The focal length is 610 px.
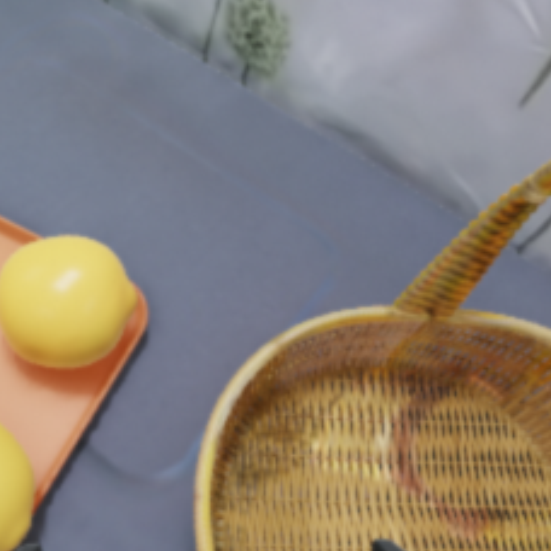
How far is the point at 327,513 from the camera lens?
35.9 centimetres

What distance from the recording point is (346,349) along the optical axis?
0.389 m

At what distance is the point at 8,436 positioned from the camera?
298 mm

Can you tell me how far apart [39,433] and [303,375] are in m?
0.168

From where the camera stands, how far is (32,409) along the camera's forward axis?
13.93 inches

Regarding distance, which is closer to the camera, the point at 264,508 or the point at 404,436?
the point at 264,508

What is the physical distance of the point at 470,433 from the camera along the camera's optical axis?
1.313 feet

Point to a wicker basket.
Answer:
(438, 296)

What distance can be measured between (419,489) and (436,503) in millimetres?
13

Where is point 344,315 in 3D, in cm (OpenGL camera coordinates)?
(3.5, -2.4, -33.9)

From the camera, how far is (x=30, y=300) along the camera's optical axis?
1.029ft

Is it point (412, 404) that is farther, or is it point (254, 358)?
point (412, 404)

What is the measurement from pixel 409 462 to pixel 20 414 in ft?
0.788

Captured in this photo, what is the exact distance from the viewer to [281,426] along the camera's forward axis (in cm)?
37.6

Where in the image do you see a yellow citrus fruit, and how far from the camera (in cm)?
(61, 283), 31.6 cm

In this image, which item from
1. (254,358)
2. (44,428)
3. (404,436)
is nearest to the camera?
(254,358)

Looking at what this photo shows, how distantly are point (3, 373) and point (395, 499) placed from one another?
0.252m

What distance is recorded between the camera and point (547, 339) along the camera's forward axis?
1.172 feet

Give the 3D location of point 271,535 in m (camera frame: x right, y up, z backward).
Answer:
(-0.003, -0.152, -0.346)
